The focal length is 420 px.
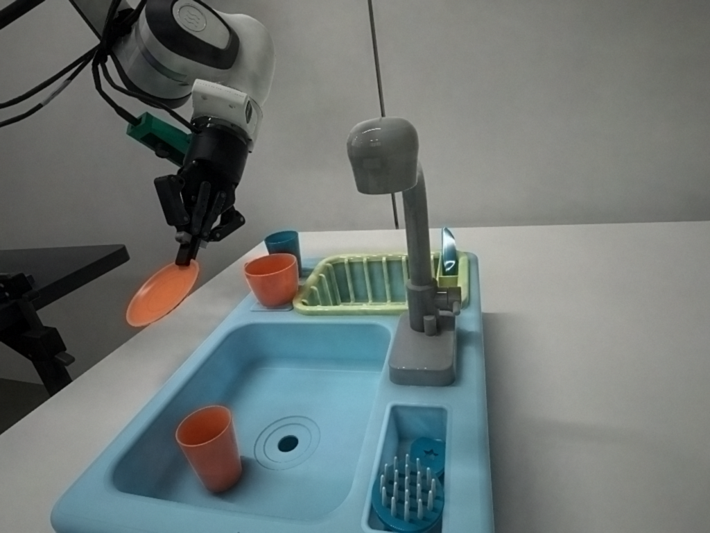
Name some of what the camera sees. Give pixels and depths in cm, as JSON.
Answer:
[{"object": "orange cup", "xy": [212, 463], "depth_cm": 30.7}, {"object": "orange plate", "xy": [162, 293], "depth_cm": 49.5}, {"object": "yellow green dish rack", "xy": [354, 306], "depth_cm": 42.1}, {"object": "grey toy faucet", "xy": [435, 334], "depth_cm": 34.1}, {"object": "blue utensil", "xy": [448, 248], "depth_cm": 50.5}, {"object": "blue brush", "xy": [417, 491], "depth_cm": 22.3}]

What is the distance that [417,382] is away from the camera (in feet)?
1.02

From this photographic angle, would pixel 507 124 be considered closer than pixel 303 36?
Yes

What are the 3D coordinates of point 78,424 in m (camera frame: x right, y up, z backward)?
(-0.319, -0.182, -0.484)

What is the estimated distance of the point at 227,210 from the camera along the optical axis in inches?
22.56

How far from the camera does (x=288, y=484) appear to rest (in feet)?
1.05

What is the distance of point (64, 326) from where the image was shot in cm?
153.6

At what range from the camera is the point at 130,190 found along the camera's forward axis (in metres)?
1.15

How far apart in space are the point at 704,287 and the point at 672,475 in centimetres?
33.7

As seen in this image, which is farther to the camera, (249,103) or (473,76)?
(473,76)

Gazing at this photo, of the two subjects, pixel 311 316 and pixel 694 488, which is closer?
pixel 694 488

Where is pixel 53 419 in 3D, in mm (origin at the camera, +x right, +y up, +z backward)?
(-359, -182, -499)

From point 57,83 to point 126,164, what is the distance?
0.25 m

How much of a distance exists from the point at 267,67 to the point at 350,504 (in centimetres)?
55.0

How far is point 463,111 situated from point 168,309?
2.037ft

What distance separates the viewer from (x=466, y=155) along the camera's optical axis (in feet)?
2.69

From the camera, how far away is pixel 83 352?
5.145ft

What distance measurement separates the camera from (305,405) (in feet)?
1.30
